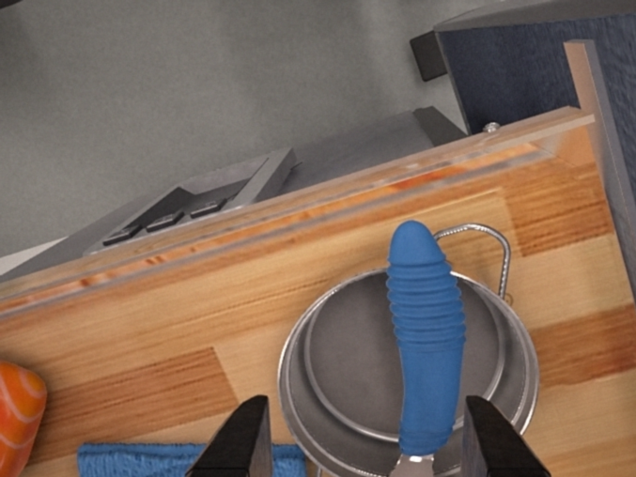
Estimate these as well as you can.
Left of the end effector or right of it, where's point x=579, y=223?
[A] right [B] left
A

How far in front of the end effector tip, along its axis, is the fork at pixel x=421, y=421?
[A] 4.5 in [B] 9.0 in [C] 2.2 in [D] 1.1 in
C

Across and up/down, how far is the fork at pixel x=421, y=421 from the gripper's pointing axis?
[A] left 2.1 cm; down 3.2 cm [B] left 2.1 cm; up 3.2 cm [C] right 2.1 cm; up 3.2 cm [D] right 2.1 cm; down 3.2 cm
D

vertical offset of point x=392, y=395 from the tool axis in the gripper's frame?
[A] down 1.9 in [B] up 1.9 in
A

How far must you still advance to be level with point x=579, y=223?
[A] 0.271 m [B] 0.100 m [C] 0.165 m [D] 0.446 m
B

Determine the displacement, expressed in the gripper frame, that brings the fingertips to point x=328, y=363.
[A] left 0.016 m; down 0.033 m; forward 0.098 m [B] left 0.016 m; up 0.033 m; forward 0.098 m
A

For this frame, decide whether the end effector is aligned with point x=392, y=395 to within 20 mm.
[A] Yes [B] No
B

